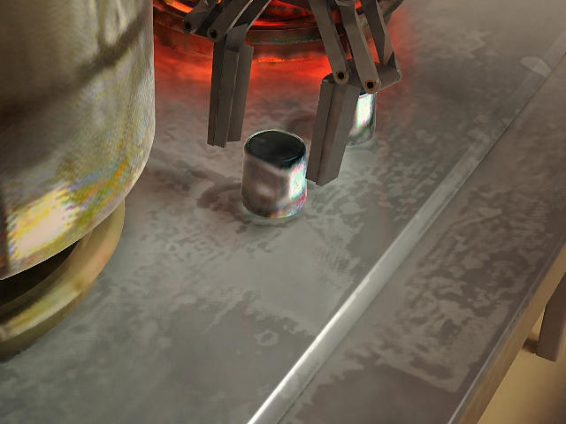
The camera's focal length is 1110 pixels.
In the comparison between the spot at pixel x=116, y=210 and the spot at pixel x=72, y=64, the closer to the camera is the spot at pixel x=72, y=64.
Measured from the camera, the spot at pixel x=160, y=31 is 0.850 m away.
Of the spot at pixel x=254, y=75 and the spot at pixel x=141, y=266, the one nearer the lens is the spot at pixel x=141, y=266.
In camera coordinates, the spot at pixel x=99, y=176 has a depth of 0.525 m.
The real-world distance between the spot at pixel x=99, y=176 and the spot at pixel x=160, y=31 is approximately 0.346 m.
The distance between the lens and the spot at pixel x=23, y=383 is 0.558 m.
